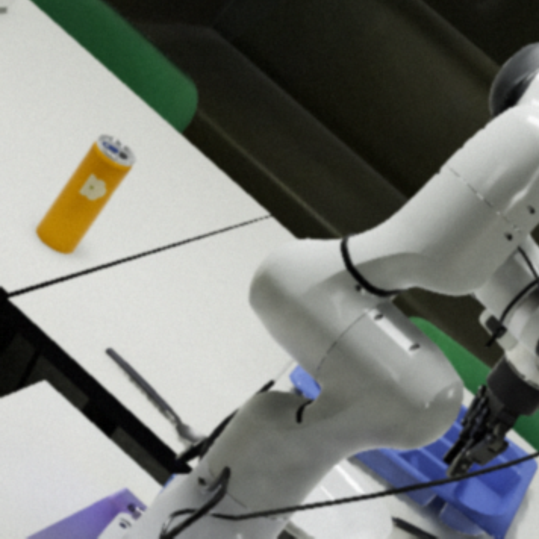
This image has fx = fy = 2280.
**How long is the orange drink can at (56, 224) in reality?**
0.16 meters.

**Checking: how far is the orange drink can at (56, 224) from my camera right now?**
The depth is 2.90 meters.

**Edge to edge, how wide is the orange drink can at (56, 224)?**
Roughly 0.06 meters.

